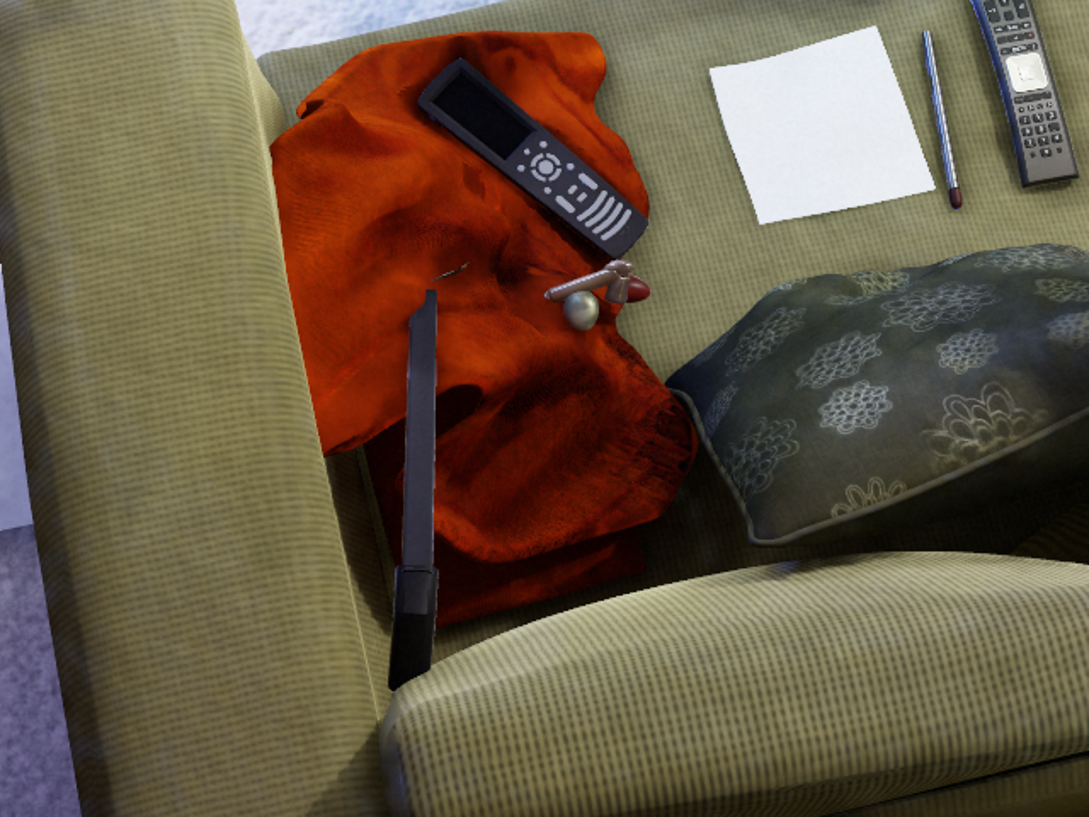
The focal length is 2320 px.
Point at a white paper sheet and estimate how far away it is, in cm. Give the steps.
Location: (798, 150)
Edges: (733, 151), (906, 107)
Size in pixels = √((906 - 733)² + (151 - 107)²) = 179 px
Actual size ≈ 16.6 cm
Depth = focal length × actual size / size in pixels = 2320 × 16.6 / 179 = 215.2 cm
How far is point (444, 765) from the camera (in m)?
1.443
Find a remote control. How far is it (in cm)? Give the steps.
Location: (1042, 155)
Edges: (1002, 95), (1054, 81)
Size in pixels = √((1054 - 1002)² + (95 - 81)²) = 54 px
Actual size ≈ 5.1 cm
Depth = focal length × actual size / size in pixels = 2320 × 5.1 / 54 = 219.1 cm
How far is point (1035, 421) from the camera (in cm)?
164.2
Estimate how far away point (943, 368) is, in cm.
168.3
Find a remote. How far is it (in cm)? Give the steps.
Location: (547, 165)
Edges: (434, 78), (634, 244)
Size in pixels = √((634 - 434)² + (244 - 78)²) = 260 px
Actual size ≈ 23.1 cm
Depth = focal length × actual size / size in pixels = 2320 × 23.1 / 260 = 206.1 cm
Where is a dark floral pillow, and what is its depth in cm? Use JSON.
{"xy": [800, 407], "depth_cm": 169.3}
